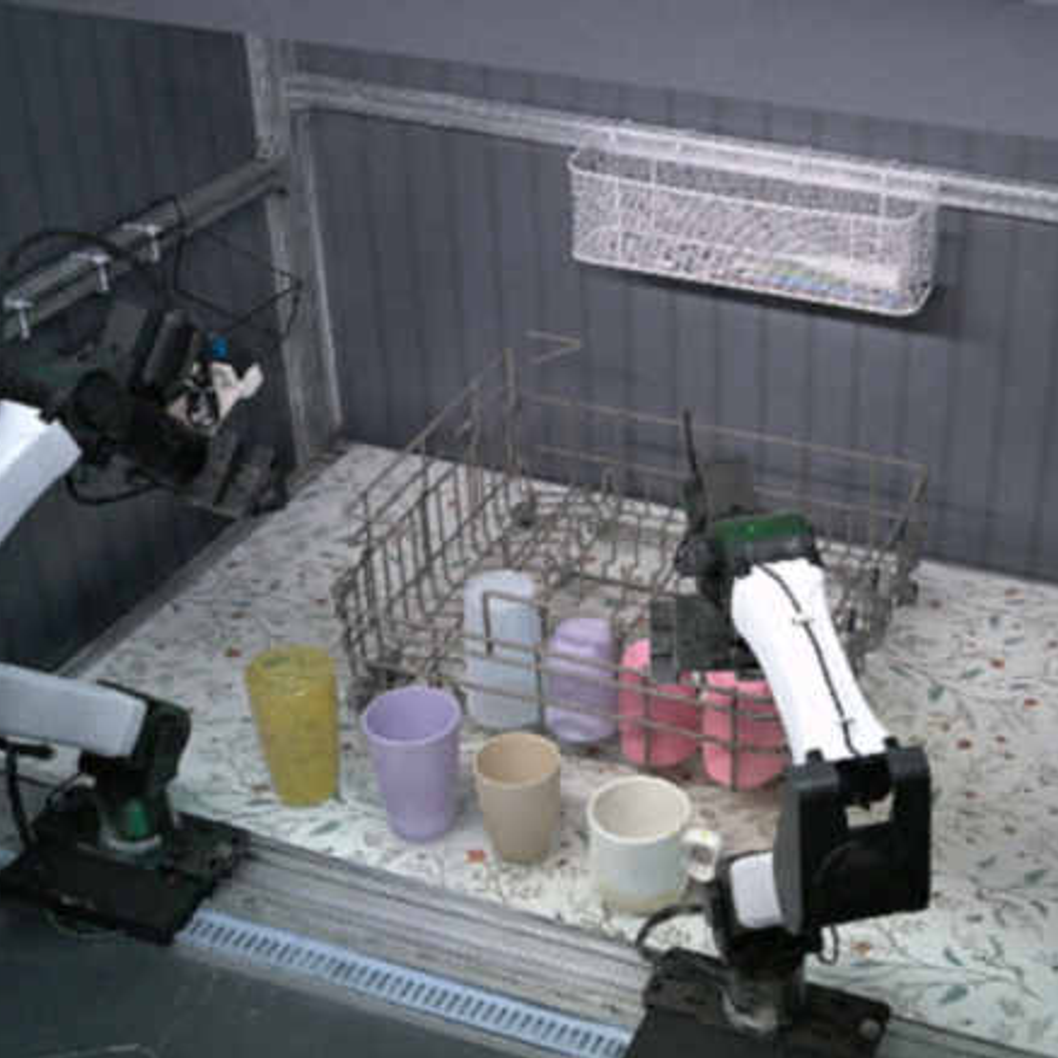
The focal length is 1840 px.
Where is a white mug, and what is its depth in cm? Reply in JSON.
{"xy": [638, 820], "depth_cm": 167.4}
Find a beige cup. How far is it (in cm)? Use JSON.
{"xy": [530, 766], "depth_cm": 170.3}
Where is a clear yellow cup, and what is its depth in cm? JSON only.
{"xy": [291, 684], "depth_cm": 175.4}
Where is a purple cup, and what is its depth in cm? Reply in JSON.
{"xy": [423, 771], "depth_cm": 165.6}
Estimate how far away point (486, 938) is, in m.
1.610
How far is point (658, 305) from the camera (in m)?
2.153
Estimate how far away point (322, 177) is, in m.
2.224
